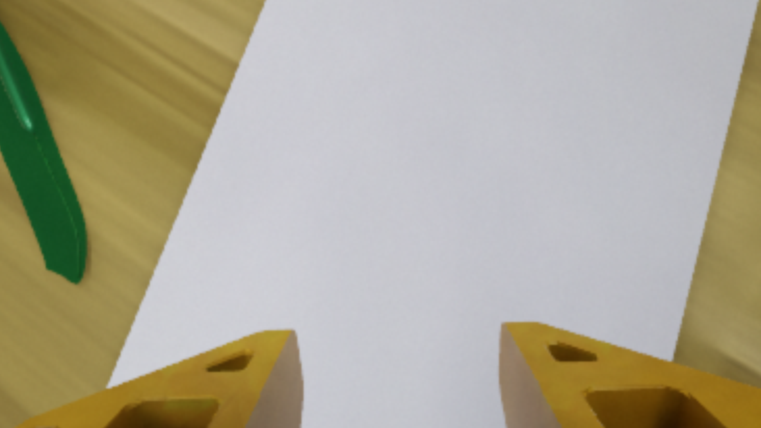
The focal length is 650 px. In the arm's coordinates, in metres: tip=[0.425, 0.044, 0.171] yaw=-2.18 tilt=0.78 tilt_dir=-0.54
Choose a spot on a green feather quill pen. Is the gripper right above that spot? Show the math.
Green feather quill pen: pixel (21, 100)
Going straight down, the gripper lands at: (428, 338)
Offset right in the image ~ -0.186 m
Offset up in the image ~ 0.116 m
Image right, in the arm's axes = (cos(yaw), sin(yaw)) = (cos(-2.18), sin(-2.18)) = (-0.572, -0.820)
Image up, in the arm's axes = (-sin(yaw), cos(yaw)) = (0.820, -0.572)
Move = offset right * image right + offset up * image up = -0.186 * (-0.572, -0.820) + 0.116 * (0.820, -0.572) = (0.202, 0.086) m
Target = tip + move = (0.425, 0.044) + (0.202, 0.086) = (0.627, 0.130) m
Distance to move = sqrt(0.202**2 + 0.086**2) = 0.220 m
Lined up (within 0.02 m)? 0.220 >= 0.02, so no
